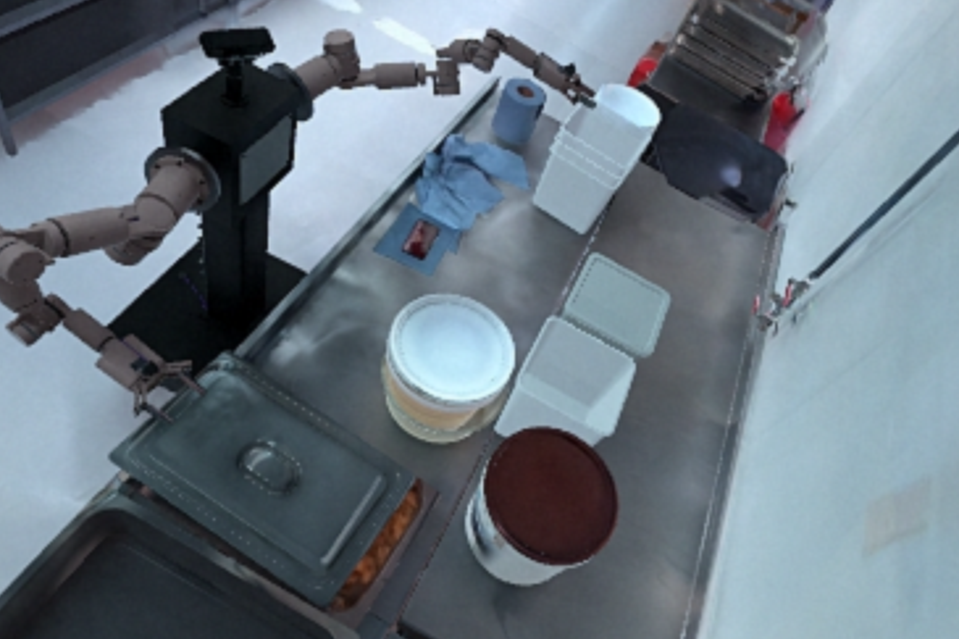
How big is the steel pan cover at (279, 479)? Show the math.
Physical span ≈ 50.9 cm
Edge pixels: (168, 402), (371, 544)
Span in pixels = √((371 - 168)² + (544 - 402)²) = 248 px
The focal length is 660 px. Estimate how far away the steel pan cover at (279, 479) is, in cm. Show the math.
Depth = focal length × physical span / span in pixels = 660 × 50.9 / 248 = 135.5 cm
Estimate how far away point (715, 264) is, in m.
2.283
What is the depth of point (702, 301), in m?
2.150
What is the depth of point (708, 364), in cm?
199.1
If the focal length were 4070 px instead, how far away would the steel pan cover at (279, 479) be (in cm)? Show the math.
Depth = focal length × physical span / span in pixels = 4070 × 50.9 / 248 = 835.3 cm
